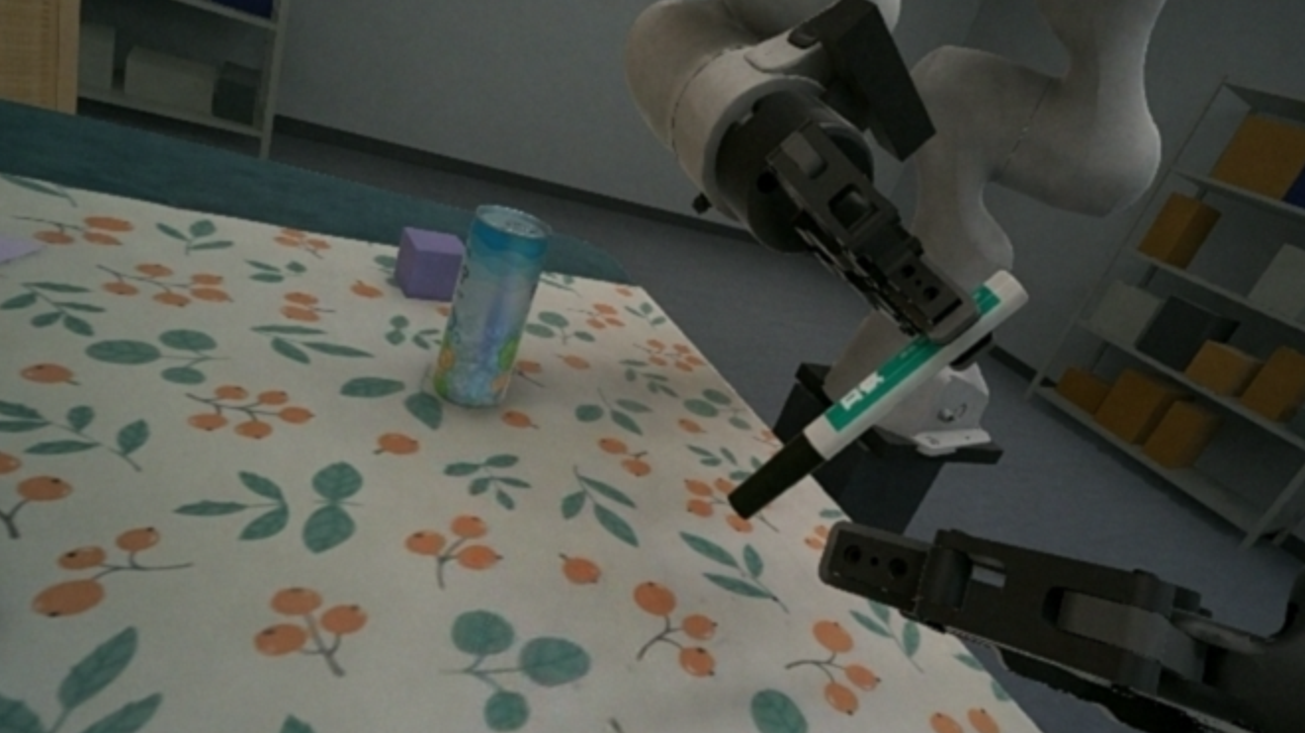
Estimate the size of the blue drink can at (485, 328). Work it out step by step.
Actual span ≈ 15.2 cm
Edge pixels: (466, 406), (516, 211)
Span in pixels = √((516 - 466)² + (406 - 211)²) = 201 px
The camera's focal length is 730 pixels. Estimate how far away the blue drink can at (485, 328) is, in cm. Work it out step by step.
Distance from the camera = focal length · actual span / span in pixels = 730 · 15.2 / 201 = 55.2 cm
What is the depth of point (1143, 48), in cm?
66.0
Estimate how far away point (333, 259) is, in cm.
70.1
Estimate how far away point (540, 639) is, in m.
0.39
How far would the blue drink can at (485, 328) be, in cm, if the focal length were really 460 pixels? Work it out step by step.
Distance from the camera = focal length · actual span / span in pixels = 460 · 15.2 / 201 = 34.8 cm
